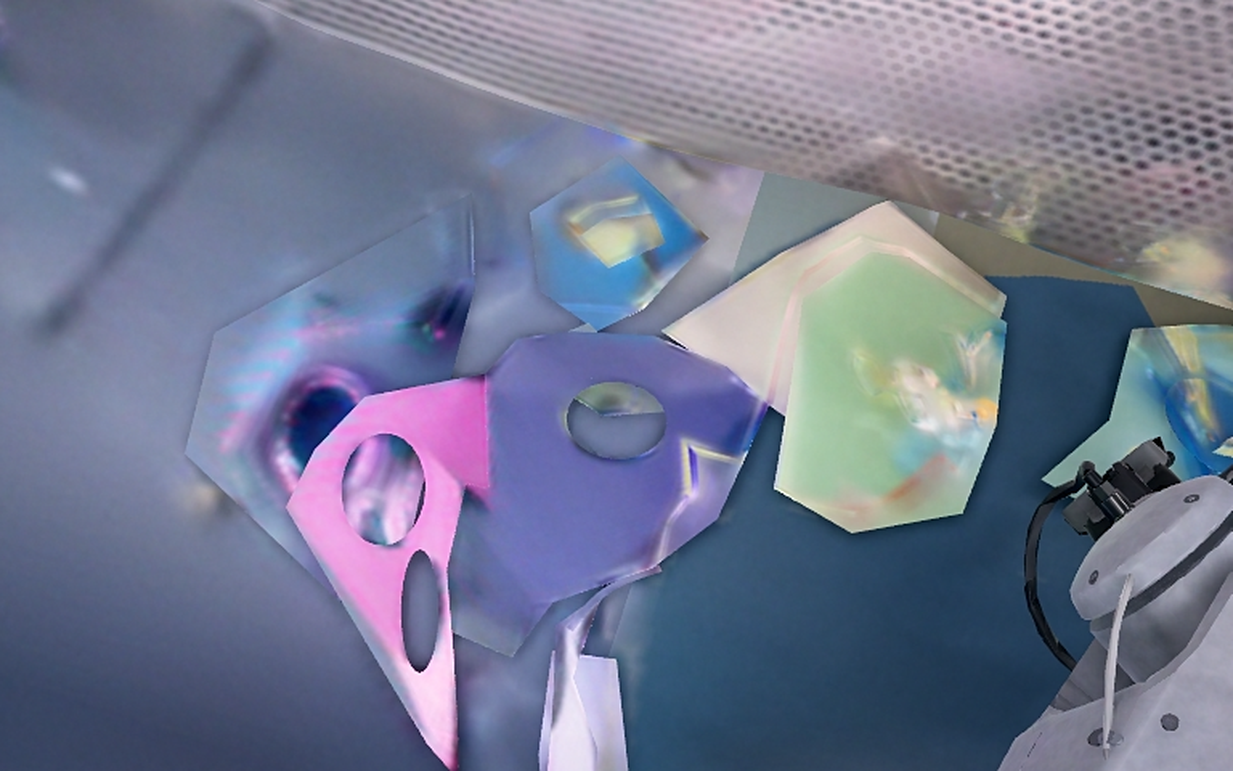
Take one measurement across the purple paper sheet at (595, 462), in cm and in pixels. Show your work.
Physical size ≈ 20.0 cm
Edge pixels: (515, 653), (649, 335)
Apparent size = √((649 − 515)² + (653 − 335)²) = 345 px
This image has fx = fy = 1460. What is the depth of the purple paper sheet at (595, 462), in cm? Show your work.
Depth = focal length × physical size / apparent size = 1460 × 20.0 / 345 = 84.6 cm
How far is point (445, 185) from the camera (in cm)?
89.3
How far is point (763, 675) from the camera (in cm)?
76.4
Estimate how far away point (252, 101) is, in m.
0.917
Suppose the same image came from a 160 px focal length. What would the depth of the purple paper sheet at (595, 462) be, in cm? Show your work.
Depth = focal length × physical size / apparent size = 160 × 20.0 / 345 = 9.3 cm
